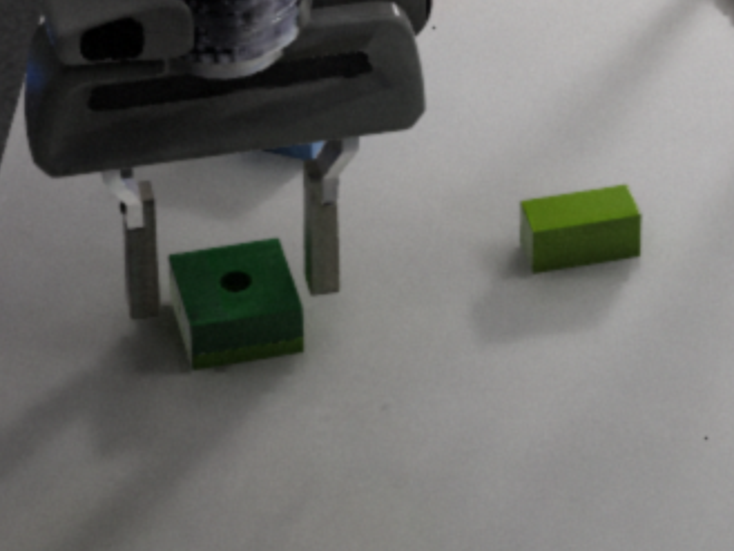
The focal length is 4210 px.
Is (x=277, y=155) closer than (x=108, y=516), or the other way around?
(x=108, y=516)

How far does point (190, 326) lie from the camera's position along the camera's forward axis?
215.9 cm

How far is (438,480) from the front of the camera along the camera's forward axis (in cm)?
211.1

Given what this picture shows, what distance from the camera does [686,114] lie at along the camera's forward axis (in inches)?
92.08

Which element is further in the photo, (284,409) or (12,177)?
(12,177)

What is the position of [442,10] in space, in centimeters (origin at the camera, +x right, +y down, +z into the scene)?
(4.4, -15.3, 241.8)

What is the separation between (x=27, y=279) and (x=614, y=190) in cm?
31.6

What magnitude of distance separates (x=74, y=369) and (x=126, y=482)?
9.3 centimetres

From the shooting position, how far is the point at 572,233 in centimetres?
222.1

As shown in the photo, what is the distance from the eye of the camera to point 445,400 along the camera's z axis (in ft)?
7.079

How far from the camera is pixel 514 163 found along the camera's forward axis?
2307 millimetres

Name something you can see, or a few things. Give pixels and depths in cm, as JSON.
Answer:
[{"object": "dark green square block", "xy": [215, 311], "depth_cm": 216.7}, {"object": "light green block", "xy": [610, 228], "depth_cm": 222.6}]

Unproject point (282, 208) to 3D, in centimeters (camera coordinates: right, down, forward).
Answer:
(-4.6, -3.6, 228.0)

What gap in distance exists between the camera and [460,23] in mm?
2408

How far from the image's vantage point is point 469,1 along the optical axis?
2.424m

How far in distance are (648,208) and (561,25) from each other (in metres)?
0.172

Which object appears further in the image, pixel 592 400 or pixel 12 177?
pixel 12 177

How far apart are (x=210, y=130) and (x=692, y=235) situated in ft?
0.994
